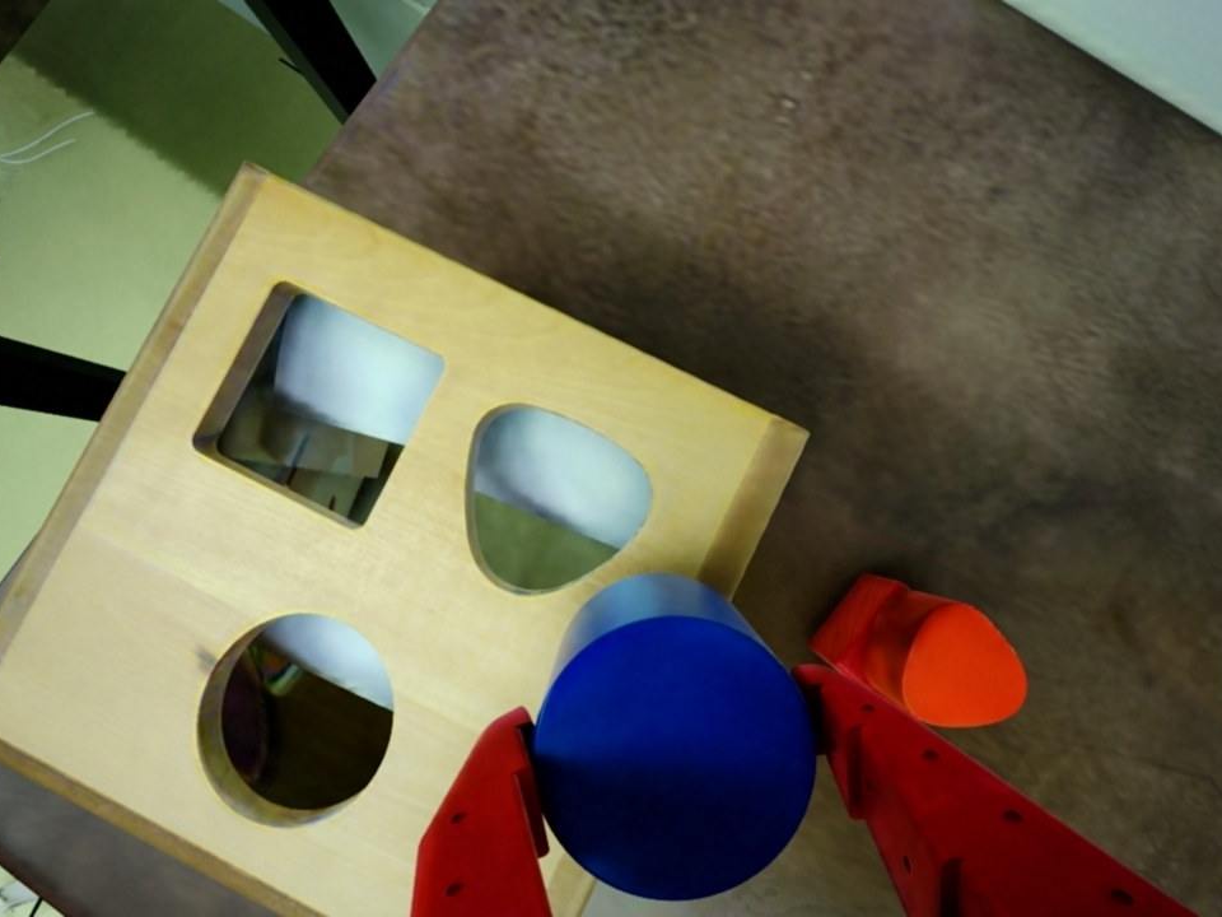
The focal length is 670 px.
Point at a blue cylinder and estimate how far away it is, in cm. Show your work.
Position in the image: (651, 710)
Edge pixels: (542, 699), (813, 783)
Span in the image = sqrt((813 - 542)^2 + (783 - 699)^2) = 284 px
Real span: about 3.6 cm
Depth = focal length * real span / span in the image = 670 * 3.6 / 284 = 8.5 cm
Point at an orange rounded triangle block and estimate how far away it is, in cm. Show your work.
Position in the image: (919, 645)
Edge pixels: (911, 713), (981, 613)
Span in the image = sqrt((981 - 911)^2 + (713 - 613)^2) = 122 px
Real span: about 3.7 cm
Depth = focal length * real span / span in the image = 670 * 3.7 / 122 = 20.3 cm
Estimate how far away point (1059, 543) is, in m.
0.276
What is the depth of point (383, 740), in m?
0.213
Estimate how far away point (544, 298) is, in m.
0.288
